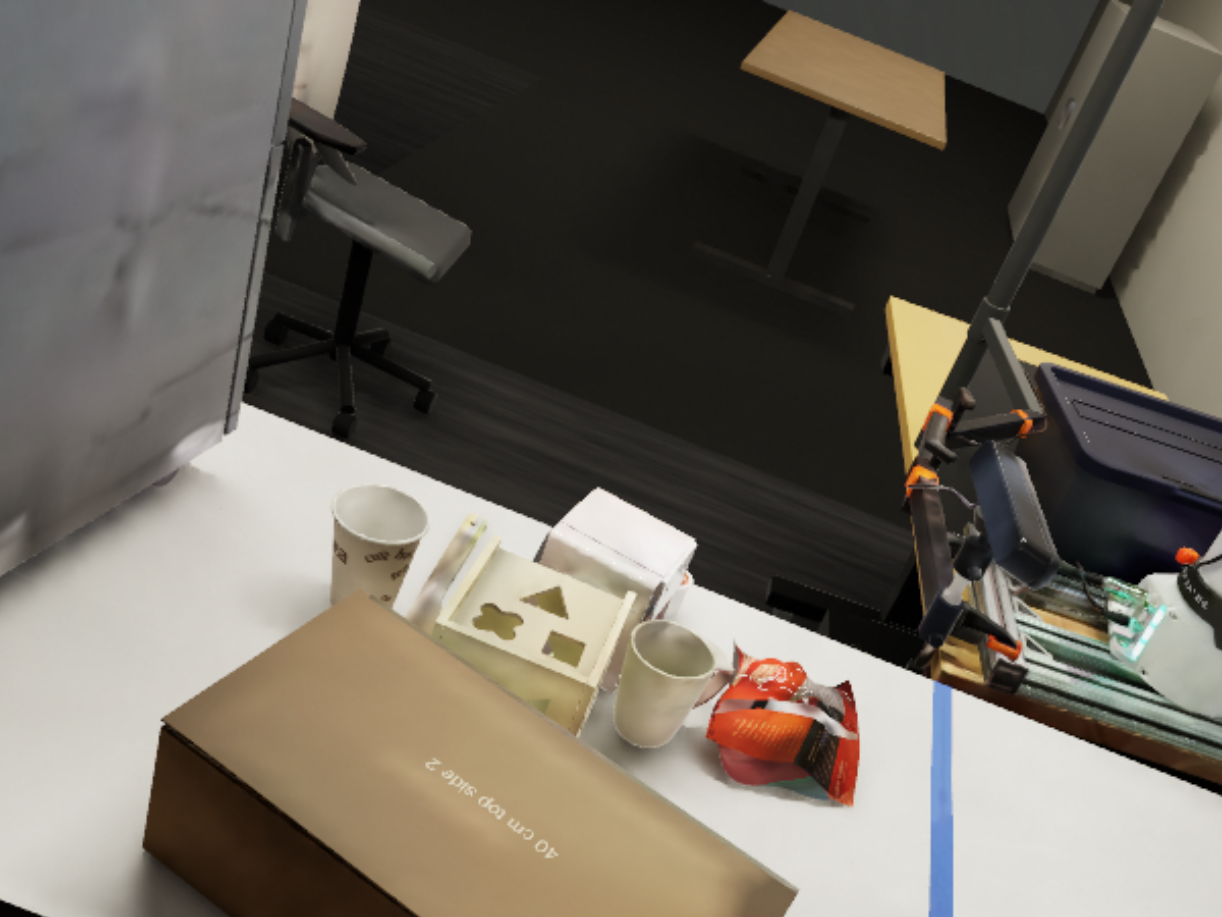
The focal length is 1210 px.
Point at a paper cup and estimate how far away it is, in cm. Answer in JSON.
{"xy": [377, 534], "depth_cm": 117.6}
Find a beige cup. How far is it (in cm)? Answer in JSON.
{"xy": [662, 663], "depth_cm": 116.4}
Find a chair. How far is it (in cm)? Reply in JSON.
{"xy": [434, 265], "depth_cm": 253.4}
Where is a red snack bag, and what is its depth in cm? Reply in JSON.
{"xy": [758, 722], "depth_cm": 114.5}
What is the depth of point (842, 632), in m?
2.396
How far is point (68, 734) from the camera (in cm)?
94.0
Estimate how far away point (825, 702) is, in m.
1.182
